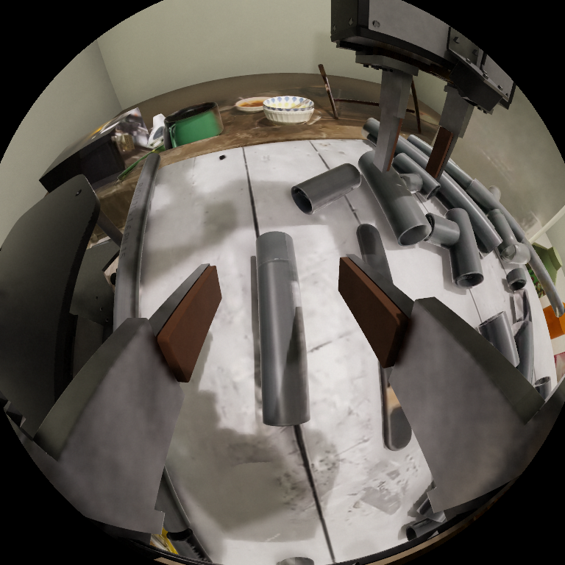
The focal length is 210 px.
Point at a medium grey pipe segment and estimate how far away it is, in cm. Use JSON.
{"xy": [285, 383], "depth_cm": 9.8}
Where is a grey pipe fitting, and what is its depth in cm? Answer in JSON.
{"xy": [466, 250], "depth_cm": 13.2}
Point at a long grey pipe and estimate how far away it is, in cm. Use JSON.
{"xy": [125, 305], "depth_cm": 12.3}
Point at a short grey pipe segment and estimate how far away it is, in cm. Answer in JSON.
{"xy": [349, 179], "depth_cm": 16.7}
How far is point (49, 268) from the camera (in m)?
0.119
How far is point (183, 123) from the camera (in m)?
0.441
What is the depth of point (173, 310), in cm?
4.9
